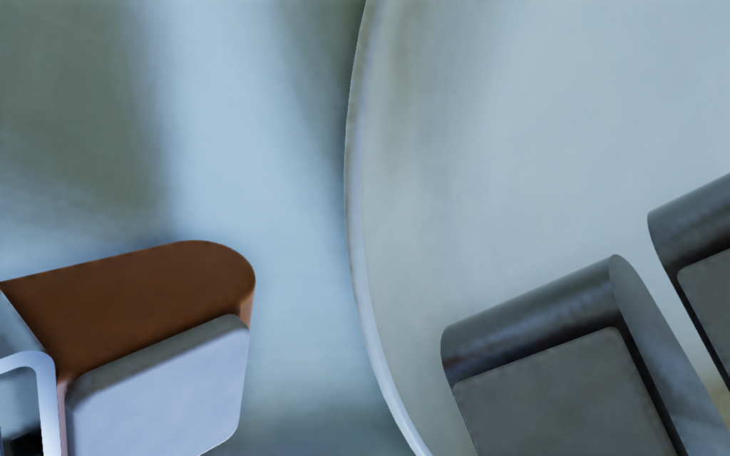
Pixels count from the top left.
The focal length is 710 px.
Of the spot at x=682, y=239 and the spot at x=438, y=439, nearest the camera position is the spot at x=682, y=239.
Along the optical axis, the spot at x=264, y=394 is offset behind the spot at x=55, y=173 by 2.7 cm.
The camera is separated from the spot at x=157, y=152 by 11.4 cm.
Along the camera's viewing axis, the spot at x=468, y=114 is 12.9 cm out.
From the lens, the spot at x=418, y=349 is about 12.6 cm away.
